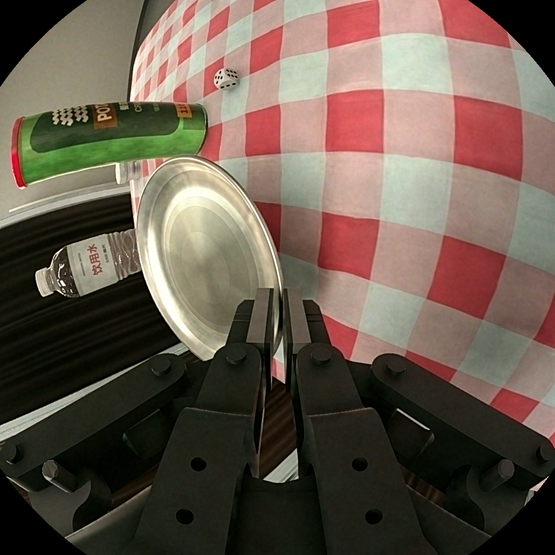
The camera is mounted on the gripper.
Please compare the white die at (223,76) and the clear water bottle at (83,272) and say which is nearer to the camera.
The nearer one is the white die.
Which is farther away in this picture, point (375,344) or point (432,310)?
Looks like point (375,344).
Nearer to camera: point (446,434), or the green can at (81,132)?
Should be point (446,434).
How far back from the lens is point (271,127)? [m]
Maybe 0.154 metres.
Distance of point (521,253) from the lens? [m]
Its depth is about 0.072 metres.
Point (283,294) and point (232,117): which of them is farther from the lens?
I think point (232,117).
